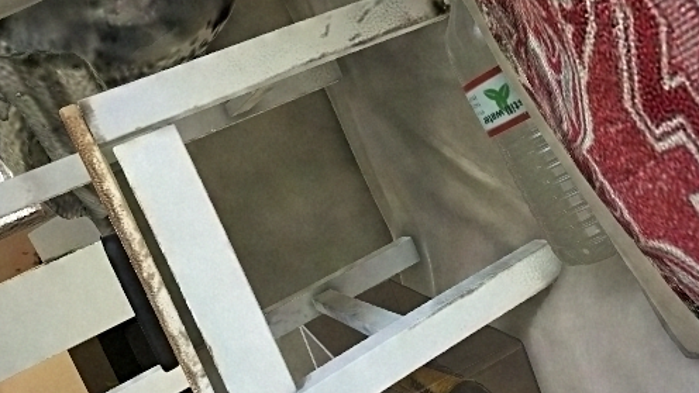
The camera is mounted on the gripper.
**What is the Euclidean distance between the white chair at column 162, row 171 and the point at column 289, row 58? Measure in inches. Round it. Return JSON.**
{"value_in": 4}

**What is the depth value of the white chair at column 162, row 171? Measure in inches. Round it. Return JSON.**
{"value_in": 16}

**Which of these two is further from the camera: the point at column 289, row 58, the point at column 348, row 165? Return JSON.**
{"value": "point at column 348, row 165"}

**From the viewpoint of this shot, is the point at column 585, row 0 under 4 inches away? Return JSON.**
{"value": false}

**Which one is closer to the lens, the point at column 344, row 0 or the point at column 596, row 309, in this image? Return JSON.**
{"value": "point at column 596, row 309"}

